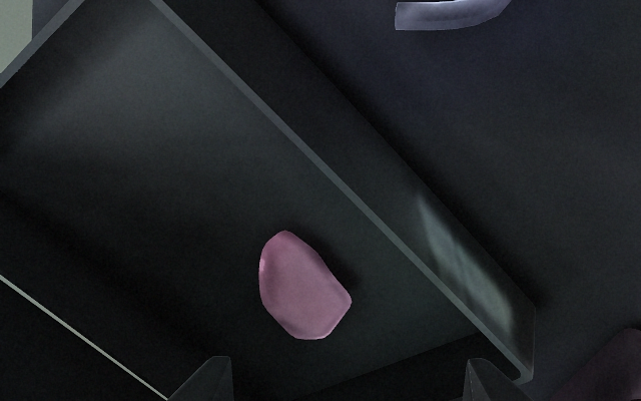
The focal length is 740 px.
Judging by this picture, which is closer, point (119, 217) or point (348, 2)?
point (348, 2)

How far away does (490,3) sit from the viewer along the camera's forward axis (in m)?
0.121

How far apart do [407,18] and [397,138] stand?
2.00 inches

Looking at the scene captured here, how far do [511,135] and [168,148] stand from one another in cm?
8.3

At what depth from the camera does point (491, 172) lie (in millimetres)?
171

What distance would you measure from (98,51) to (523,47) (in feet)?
0.310

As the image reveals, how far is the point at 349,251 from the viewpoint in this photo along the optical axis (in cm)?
19.6

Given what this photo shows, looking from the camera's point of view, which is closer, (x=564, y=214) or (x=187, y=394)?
(x=187, y=394)

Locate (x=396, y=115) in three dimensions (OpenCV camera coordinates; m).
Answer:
(0.017, -0.019, 0.167)

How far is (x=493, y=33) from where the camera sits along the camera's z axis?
0.148 metres

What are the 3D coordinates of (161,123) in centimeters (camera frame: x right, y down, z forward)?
(-3.9, -1.9, 18.1)

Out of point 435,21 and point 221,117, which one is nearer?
point 435,21

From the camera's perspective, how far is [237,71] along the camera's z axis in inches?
5.62

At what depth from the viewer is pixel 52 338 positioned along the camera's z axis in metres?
0.204

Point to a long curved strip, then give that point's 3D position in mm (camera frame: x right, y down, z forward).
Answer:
[439,10], at (20, -31, 122)

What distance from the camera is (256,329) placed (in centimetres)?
22.6

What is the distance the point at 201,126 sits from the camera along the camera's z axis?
7.04 inches

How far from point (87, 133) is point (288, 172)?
0.173 ft
